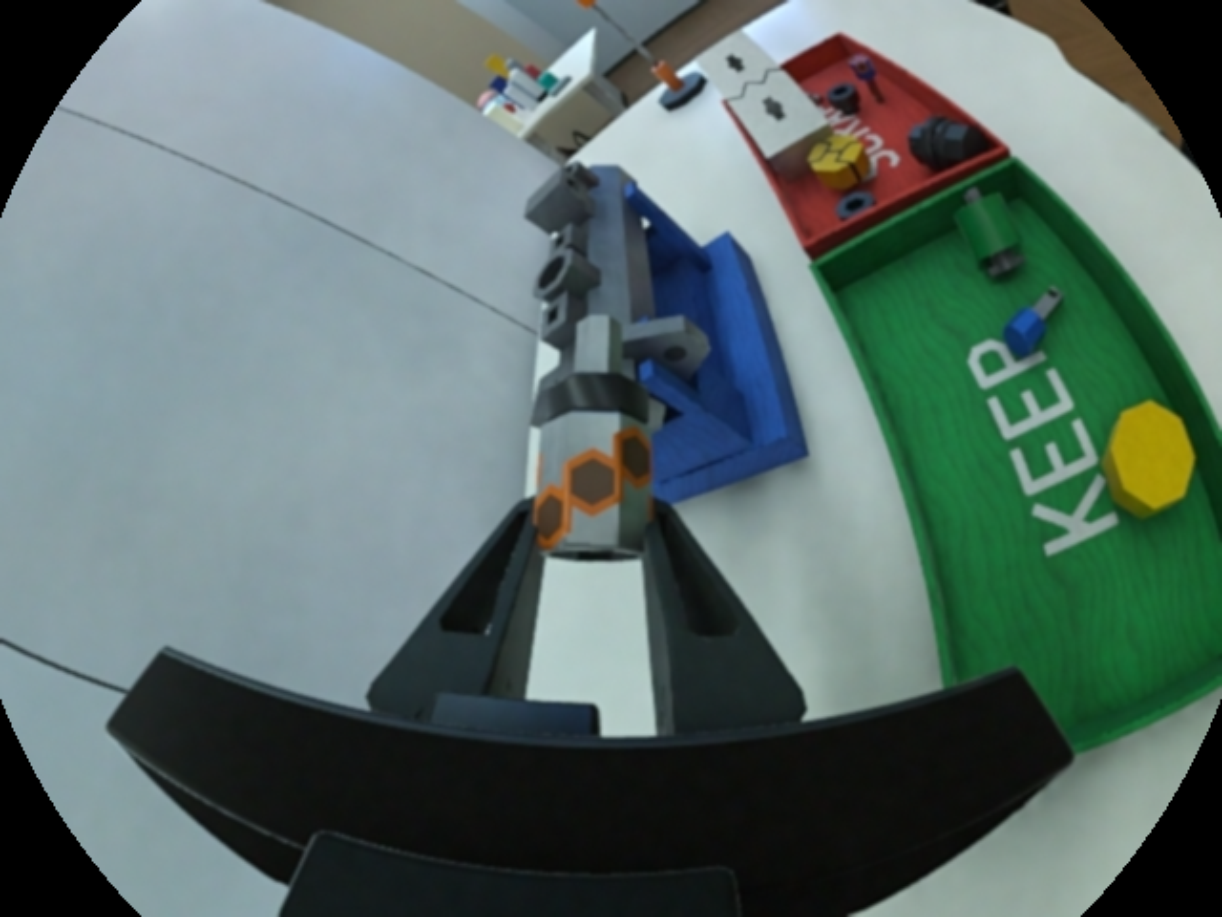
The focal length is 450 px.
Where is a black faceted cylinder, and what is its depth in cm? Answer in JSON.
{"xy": [942, 149], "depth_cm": 16.0}
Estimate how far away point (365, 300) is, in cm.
33.6
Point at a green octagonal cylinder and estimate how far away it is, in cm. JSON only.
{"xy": [997, 230], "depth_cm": 13.5}
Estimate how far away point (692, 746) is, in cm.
3.2
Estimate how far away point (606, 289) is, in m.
0.190
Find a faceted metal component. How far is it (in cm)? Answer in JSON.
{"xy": [577, 524], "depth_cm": 9.0}
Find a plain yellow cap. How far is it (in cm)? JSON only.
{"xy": [1123, 465], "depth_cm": 8.5}
